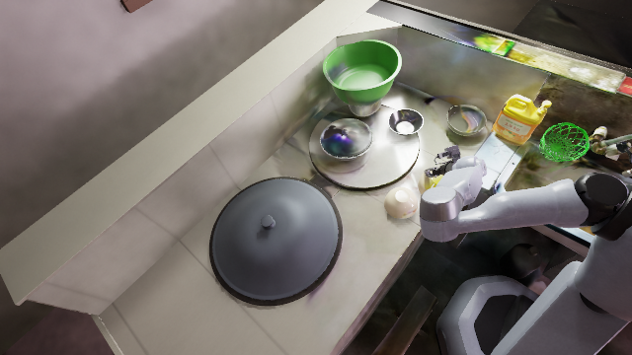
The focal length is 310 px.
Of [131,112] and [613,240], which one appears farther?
[131,112]

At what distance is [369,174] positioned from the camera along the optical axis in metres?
1.404

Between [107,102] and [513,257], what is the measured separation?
7.444 ft

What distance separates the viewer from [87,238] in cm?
105.9

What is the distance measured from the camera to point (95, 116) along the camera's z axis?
162.1cm

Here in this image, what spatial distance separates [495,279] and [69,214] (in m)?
1.838

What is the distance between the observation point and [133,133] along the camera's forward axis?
5.986 feet

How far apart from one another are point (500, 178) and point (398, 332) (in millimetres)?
829

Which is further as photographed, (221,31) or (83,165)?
(221,31)

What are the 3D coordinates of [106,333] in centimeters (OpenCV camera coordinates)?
(-80.3, 59.9, 120.1)

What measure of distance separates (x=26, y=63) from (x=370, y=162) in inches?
60.03

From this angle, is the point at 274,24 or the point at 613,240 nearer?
the point at 613,240

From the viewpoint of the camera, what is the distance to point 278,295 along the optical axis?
117.7 cm

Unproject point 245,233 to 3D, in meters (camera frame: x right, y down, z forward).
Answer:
(-0.280, 0.221, 1.244)

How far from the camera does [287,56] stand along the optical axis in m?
1.444

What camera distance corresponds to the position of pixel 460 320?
1.436 m

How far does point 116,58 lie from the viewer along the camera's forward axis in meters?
1.556
